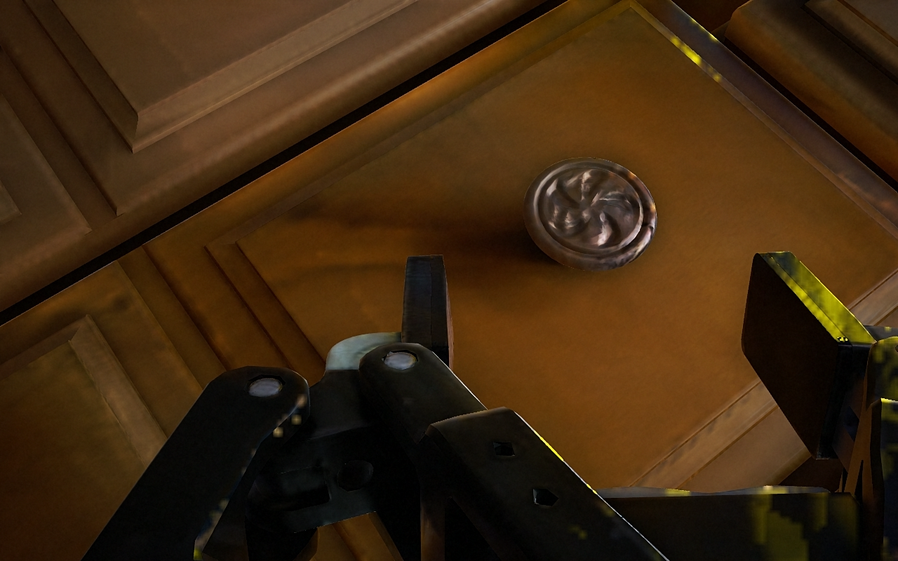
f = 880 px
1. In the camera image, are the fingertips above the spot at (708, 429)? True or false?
true
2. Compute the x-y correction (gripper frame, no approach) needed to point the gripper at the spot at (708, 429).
32 millimetres to the right, 42 millimetres down
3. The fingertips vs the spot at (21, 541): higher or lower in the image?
higher
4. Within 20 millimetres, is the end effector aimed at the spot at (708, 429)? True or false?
false
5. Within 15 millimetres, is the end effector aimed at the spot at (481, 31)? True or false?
false
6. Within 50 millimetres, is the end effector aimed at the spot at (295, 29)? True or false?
false
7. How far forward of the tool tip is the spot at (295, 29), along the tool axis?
107 millimetres
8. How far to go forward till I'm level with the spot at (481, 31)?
130 millimetres
